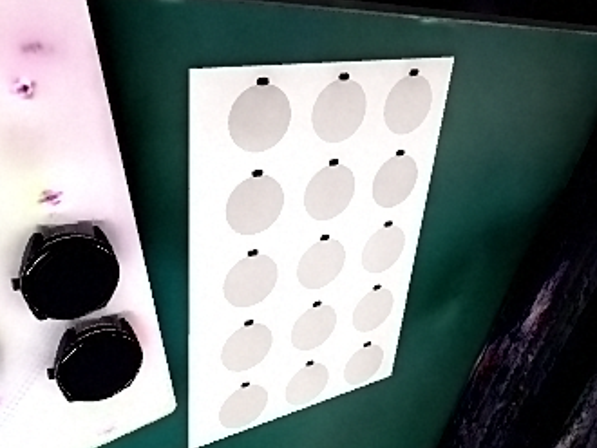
distance between the spot at (x=400, y=405) and the white board at (x=216, y=156) = 0.280 m
camera depth of the white board at (x=216, y=156) = 0.318 m
camera range to the spot at (x=400, y=405) = 0.503 m
the spot at (x=44, y=179) distance to camera = 0.270 m
depth reading for the spot at (x=565, y=167) = 0.479 m
direct distance the spot at (x=254, y=378)–the spot at (x=283, y=412) = 0.045 m
